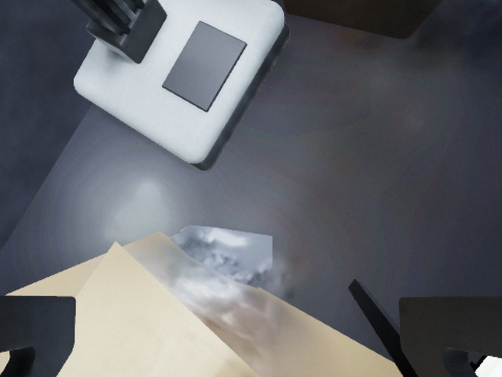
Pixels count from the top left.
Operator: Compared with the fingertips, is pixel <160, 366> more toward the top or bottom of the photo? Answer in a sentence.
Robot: Pixel <160, 366> is closer to the bottom edge than the fingertips.
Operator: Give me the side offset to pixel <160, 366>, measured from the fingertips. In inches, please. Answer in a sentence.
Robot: The left/right gap between the gripper fingers and pixel <160, 366> measures 2.9 inches left.
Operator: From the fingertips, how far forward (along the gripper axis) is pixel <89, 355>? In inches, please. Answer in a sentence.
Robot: Only counting the approach direction, pixel <89, 355> is forward of the fingertip plane by 8.1 inches.
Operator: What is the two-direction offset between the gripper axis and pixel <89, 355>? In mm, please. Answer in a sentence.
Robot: The alignment correction needed for pixel <89, 355> in the end effector's frame is 149 millimetres left and 130 millimetres down.
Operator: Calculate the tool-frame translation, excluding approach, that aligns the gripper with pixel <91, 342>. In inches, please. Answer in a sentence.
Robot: The in-plane displacement from the gripper axis to pixel <91, 342> amounts to 5.9 inches left and 4.7 inches down.
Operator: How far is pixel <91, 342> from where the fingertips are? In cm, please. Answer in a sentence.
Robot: Pixel <91, 342> lies roughly 28.1 centimetres from the fingertips.
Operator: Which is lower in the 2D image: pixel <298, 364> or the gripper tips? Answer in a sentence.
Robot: In the 2D image, pixel <298, 364> appears lower than the gripper tips.
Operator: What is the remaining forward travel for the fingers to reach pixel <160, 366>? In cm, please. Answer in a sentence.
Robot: The fingertips would draw level with pixel <160, 366> after a forward move of 19.7 centimetres.
